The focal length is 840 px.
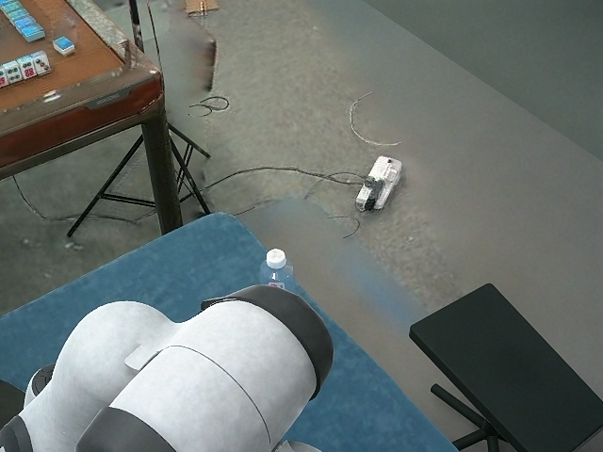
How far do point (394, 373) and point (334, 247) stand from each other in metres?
0.496

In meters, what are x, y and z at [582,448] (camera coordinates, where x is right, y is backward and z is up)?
(0.736, -2.192, -0.583)

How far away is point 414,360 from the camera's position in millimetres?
2377

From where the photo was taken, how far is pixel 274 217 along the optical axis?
2.758 meters

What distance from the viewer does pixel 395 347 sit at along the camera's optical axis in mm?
2408

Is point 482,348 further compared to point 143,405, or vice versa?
point 482,348

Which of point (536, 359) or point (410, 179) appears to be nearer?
point (536, 359)

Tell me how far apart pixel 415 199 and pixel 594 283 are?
2.072 ft

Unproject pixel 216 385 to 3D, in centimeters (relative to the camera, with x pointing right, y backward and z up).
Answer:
(-5.9, -57.6, -11.0)

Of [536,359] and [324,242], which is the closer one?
[536,359]

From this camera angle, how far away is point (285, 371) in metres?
0.607

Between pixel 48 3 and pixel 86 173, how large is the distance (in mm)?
792

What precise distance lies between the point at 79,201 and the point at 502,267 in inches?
55.05

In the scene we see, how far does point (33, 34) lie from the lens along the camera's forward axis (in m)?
2.088

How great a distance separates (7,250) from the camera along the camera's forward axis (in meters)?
2.654

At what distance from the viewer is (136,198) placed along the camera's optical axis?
110.79 inches

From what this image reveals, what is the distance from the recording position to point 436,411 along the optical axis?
2.264 m
